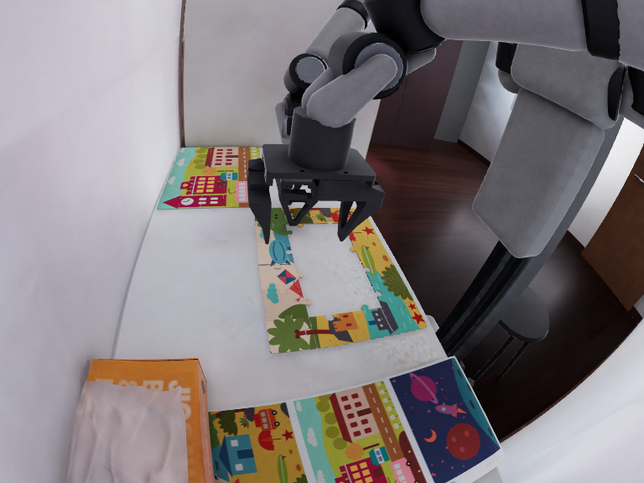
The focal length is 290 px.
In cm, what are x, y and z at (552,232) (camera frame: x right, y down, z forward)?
(42.1, -1.6, 42.5)

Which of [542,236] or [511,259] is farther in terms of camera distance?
[511,259]

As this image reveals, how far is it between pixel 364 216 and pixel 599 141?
0.422m

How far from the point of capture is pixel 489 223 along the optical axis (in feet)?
1.671

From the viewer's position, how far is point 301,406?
11.68 inches

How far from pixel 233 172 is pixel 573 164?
27.30 inches

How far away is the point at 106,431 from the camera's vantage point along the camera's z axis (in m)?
0.164

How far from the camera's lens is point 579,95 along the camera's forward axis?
26.3 cm

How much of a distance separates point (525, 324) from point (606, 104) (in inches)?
32.45

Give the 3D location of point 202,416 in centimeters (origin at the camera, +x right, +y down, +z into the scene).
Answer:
(-11.2, 16.4, 22.8)

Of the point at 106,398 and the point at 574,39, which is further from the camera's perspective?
the point at 106,398

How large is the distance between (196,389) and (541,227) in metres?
0.541

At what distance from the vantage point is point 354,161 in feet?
0.928

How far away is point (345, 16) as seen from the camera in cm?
39.0

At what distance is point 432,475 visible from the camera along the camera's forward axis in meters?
0.241

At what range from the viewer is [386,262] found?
0.510 metres

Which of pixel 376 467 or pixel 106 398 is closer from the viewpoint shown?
pixel 106 398
